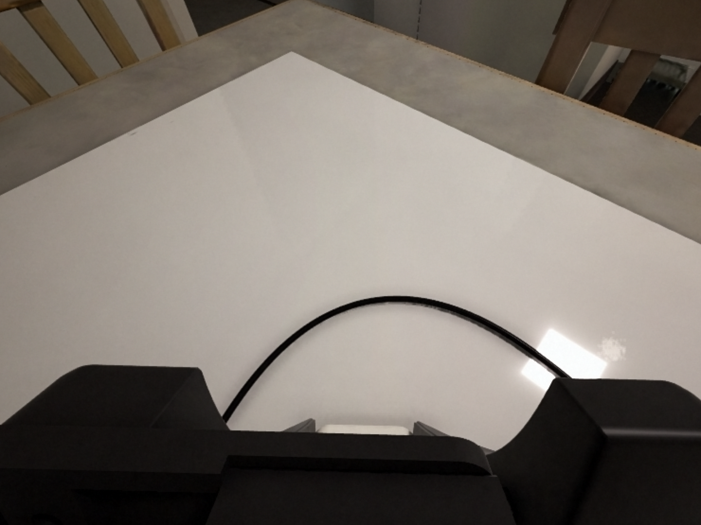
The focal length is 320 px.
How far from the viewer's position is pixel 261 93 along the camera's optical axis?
1.079 ft

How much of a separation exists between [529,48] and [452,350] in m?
1.675

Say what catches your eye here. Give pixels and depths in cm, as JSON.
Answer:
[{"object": "black charger cable", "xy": [473, 315], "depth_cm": 18.4}]

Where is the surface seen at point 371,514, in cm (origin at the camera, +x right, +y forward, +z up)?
(0.2, 3.1, -2.4)

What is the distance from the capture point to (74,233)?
0.793 ft

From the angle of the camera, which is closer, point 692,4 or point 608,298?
point 608,298

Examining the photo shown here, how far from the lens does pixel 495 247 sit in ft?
0.697

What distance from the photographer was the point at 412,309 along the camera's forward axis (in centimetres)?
19.3

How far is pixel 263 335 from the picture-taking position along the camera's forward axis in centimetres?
19.1

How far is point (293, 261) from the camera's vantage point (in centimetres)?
21.7

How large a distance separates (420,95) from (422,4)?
1659mm

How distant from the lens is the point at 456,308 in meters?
0.187

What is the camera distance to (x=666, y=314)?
180 millimetres

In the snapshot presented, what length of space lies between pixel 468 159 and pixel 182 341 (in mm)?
247

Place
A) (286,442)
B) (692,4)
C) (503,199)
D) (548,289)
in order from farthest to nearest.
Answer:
1. (692,4)
2. (503,199)
3. (548,289)
4. (286,442)

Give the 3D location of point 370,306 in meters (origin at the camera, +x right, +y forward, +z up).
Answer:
(0.014, 0.196, -0.027)

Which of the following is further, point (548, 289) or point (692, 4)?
point (692, 4)

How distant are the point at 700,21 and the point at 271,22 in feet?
1.508
